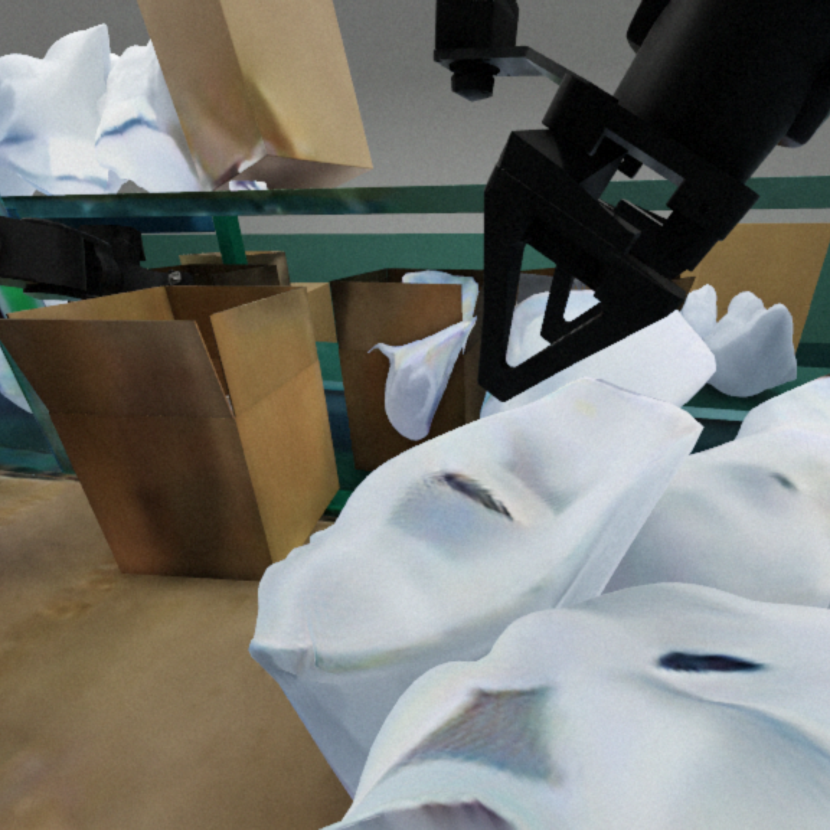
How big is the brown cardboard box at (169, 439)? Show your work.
Physical size ≈ 32.4 cm
Edges: (144, 289), (193, 577)
Apparent size = sqrt((193 - 144)^2 + (577 - 289)^2) = 292 px
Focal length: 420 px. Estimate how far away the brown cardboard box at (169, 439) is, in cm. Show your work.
Depth = focal length * physical size / apparent size = 420 * 32.4 / 292 = 46.6 cm
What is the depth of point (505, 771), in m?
0.109
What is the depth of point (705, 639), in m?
0.168
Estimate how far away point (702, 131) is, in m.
0.129
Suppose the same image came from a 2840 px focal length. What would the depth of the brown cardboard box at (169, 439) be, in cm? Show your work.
Depth = focal length * physical size / apparent size = 2840 * 32.4 / 292 = 315.1 cm
